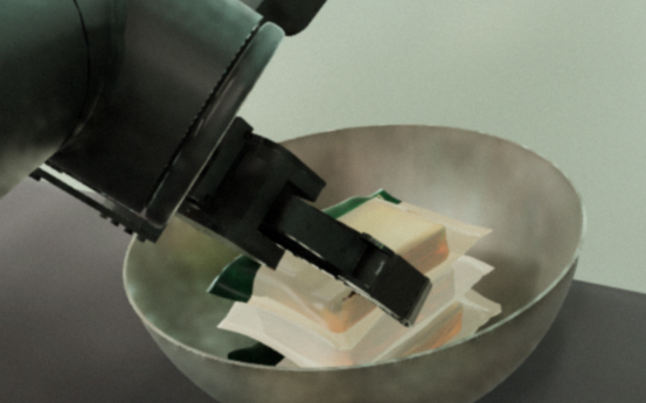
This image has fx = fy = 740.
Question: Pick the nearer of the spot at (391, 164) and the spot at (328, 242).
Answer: the spot at (328, 242)

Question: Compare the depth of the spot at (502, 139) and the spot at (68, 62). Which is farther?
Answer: the spot at (502, 139)

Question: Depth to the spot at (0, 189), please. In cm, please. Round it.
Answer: 16 centimeters

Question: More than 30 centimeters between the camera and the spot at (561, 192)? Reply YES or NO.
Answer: YES

